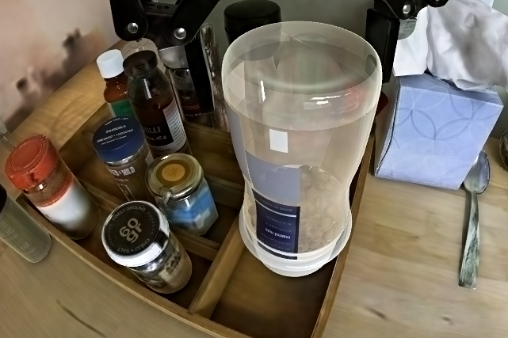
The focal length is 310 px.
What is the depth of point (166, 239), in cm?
20.4
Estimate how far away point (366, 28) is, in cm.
15.1
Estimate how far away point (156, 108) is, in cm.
28.0
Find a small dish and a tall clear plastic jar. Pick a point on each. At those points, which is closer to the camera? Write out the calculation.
Small dish: at (507, 144), depth: about 33.6 cm
Tall clear plastic jar: at (291, 187), depth: about 15.3 cm
Depths: 15.3 < 33.6
Closer: tall clear plastic jar
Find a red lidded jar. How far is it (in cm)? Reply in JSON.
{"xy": [70, 209], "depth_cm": 25.5}
